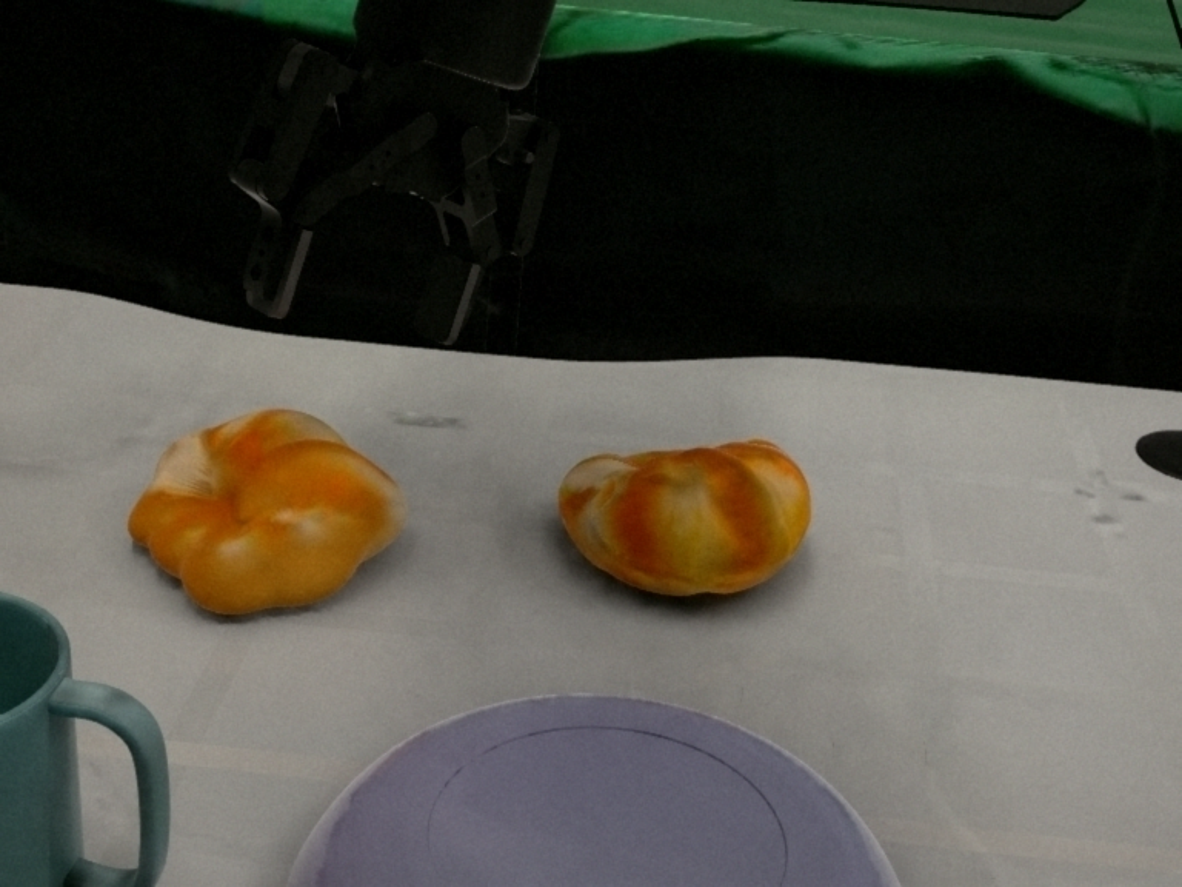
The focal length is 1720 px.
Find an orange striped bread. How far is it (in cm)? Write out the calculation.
Pixel: (693, 539)
Endpoints: (569, 532), (811, 508)
Size in pixels = √((811 - 569)² + (532 - 508)²) = 243 px
True size ≈ 10.2 cm
Depth = focal length × true size / size in pixels = 1720 × 10.2 / 243 = 72.2 cm
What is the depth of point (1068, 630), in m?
0.71
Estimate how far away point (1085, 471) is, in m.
0.84
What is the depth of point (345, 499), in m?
0.69
